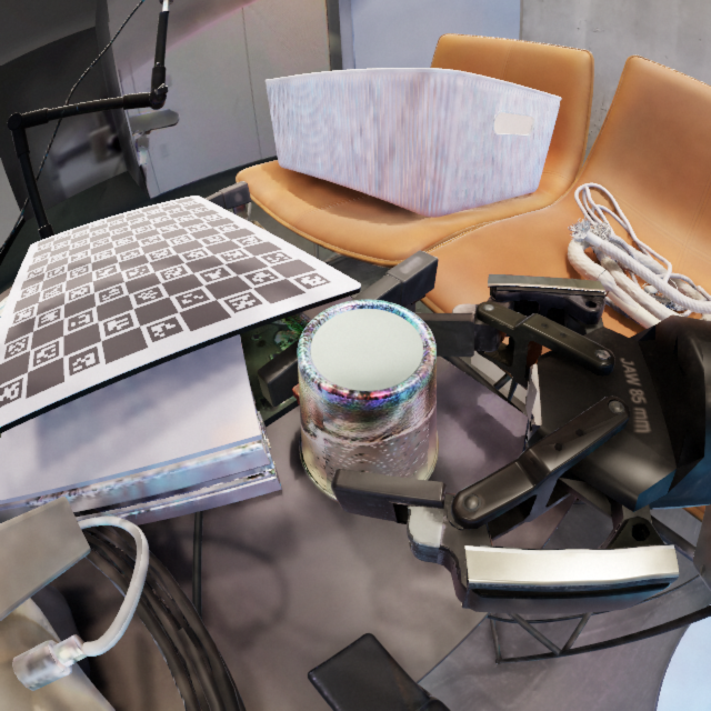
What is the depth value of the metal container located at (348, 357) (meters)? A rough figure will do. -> Approximately 0.13m.
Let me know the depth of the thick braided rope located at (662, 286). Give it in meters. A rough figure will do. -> Approximately 0.28m.
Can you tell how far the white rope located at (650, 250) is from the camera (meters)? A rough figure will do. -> Approximately 0.36m.
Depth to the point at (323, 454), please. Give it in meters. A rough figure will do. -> Approximately 0.14m.
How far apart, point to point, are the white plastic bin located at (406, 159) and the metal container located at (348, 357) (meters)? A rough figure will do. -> Approximately 0.30m.
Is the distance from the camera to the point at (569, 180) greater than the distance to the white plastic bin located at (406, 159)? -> Yes.
